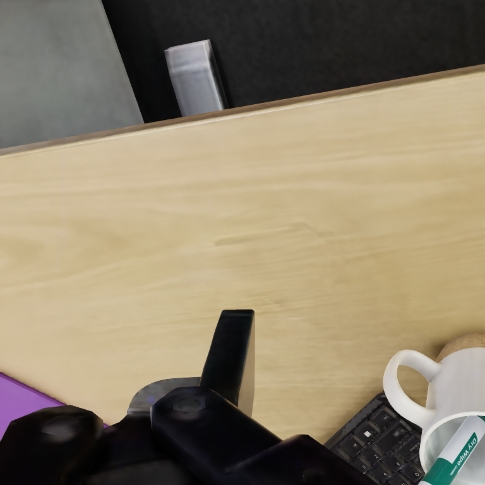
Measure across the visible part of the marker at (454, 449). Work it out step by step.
Real size ≈ 1.8 cm
Endpoints: (447, 444), (467, 459)
Size in the image = √((467 - 447)² + (459 - 444)²) = 25 px
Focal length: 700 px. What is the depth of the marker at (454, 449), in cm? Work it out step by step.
Distance from the camera = focal length × real size / size in the image = 700 × 1.8 / 25 = 50.4 cm
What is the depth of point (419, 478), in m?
0.654
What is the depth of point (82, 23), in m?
1.247
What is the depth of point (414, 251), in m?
0.580
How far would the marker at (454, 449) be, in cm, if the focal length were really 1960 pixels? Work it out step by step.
Distance from the camera = focal length × real size / size in the image = 1960 × 1.8 / 25 = 141.1 cm
